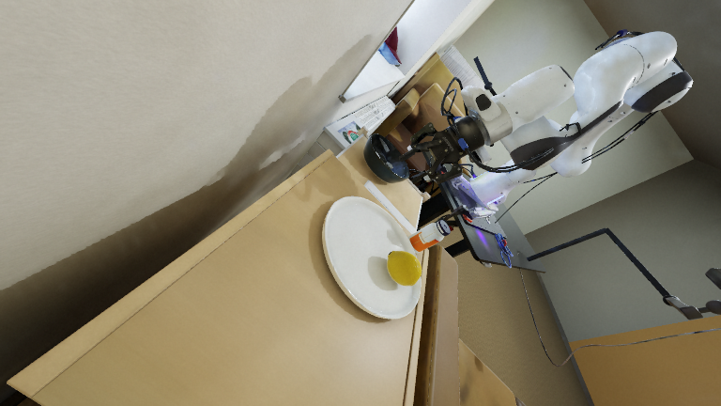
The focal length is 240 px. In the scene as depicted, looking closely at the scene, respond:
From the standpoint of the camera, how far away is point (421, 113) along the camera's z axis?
85.80 inches

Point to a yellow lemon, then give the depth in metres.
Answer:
[404,270], 0.453 metres

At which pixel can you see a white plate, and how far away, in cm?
(360, 223), 52.3 cm

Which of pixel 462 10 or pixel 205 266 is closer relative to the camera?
pixel 205 266

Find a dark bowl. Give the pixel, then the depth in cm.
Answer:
[390, 174], 72.8 cm

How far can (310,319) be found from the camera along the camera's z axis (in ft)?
1.103

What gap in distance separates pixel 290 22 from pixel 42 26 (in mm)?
218

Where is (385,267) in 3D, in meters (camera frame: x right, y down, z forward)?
(0.052, 0.135, 0.496)

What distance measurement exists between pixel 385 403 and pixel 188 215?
0.513 meters

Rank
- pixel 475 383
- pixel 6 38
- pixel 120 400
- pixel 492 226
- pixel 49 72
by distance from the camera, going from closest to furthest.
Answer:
pixel 6 38 → pixel 49 72 → pixel 120 400 → pixel 475 383 → pixel 492 226

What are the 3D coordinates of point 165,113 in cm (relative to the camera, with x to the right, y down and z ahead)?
(-19.9, -9.2, 24.2)

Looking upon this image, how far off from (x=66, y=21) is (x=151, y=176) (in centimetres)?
21.0

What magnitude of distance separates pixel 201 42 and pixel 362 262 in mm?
387

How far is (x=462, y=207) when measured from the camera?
0.941 m

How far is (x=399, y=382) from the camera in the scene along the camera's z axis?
377 mm

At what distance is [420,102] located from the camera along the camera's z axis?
213.9 cm

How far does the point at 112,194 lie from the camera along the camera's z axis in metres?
0.272

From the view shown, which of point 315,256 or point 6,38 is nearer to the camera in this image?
point 6,38

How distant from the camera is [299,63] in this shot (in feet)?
1.254

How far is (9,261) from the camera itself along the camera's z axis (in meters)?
0.231
